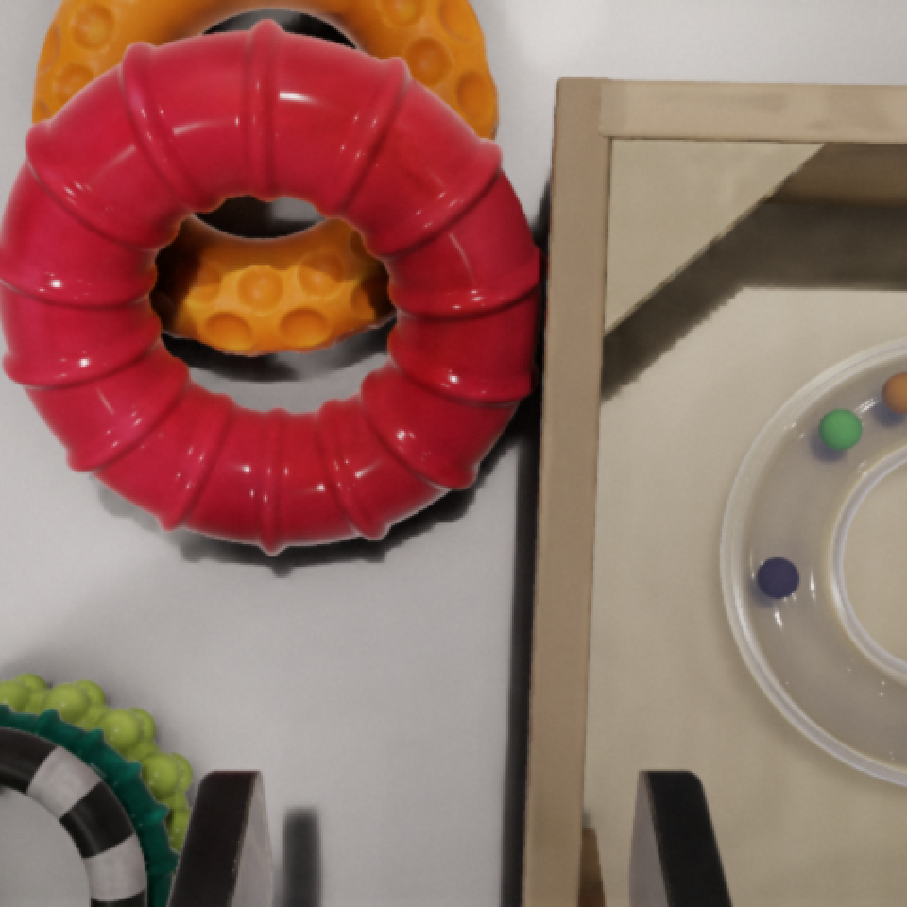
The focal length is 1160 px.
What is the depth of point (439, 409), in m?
0.198
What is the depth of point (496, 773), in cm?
23.3
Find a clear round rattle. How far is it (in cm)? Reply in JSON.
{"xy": [783, 569], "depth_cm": 20.3}
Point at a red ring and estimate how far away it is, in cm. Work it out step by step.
Location: (123, 405)
Endpoints: (2, 329), (536, 246)
Size in the image = sqrt((536 - 2)^2 + (329 - 246)^2) = 540 px
Real size ≈ 8.9 cm
Distance = focal length * real size / size in the image = 1160 * 8.9 / 540 = 19.1 cm
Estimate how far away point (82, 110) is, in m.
0.178
